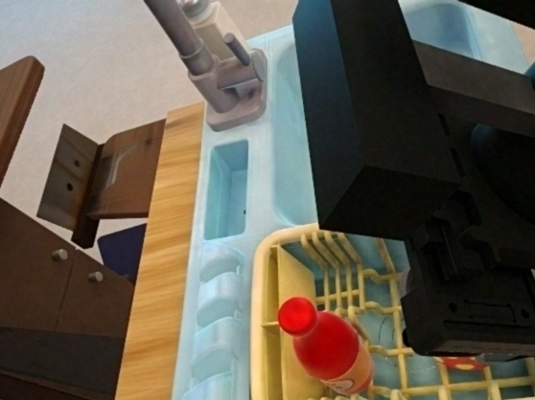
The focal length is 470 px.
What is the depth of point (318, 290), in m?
0.364
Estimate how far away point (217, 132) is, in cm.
41.3
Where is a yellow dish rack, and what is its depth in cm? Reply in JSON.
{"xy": [284, 393], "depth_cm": 27.0}
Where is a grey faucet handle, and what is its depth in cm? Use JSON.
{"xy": [232, 41], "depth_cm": 34.1}
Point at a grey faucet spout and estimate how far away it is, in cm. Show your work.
Location: (174, 21)
Endpoints: (170, 39), (191, 25)
Size in pixels = √((191 - 170)² + (39 - 25)²) = 25 px
Real size ≈ 1.9 cm
Distance from the camera = focal length × real size / size in pixels = 470 × 1.9 / 25 = 35.7 cm
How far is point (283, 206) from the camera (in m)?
0.368
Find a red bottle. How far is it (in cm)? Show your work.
Location: (324, 352)
Endpoints: (298, 362), (353, 327)
Size in pixels = √((353 - 298)² + (362 - 327)²) = 65 px
Real size ≈ 3.5 cm
Distance from the camera = focal length × real size / size in pixels = 470 × 3.5 / 65 = 25.3 cm
